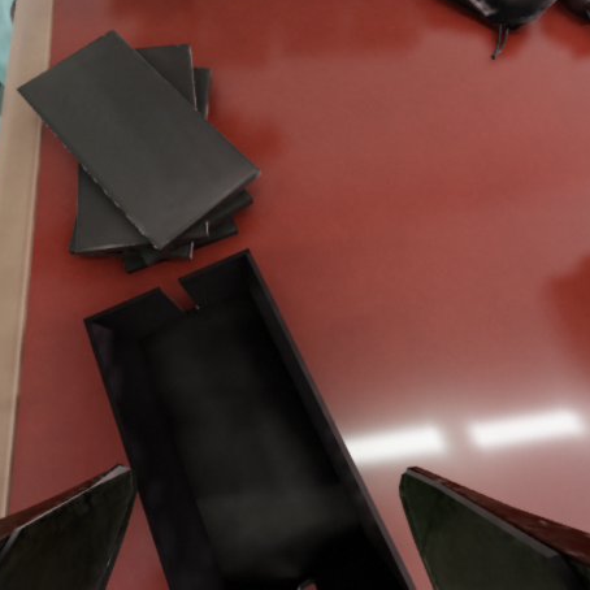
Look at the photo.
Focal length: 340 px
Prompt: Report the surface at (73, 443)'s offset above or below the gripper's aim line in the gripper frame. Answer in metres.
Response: down by 0.09 metres

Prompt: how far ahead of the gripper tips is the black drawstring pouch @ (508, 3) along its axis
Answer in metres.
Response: about 0.32 metres

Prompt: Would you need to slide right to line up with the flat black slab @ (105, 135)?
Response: nope

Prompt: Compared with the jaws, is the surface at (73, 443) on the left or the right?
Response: left

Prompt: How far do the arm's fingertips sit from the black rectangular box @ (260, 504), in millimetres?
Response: about 132 millimetres

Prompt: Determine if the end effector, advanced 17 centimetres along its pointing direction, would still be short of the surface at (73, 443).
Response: nope

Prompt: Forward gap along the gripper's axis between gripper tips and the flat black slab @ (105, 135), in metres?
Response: about 0.19 metres

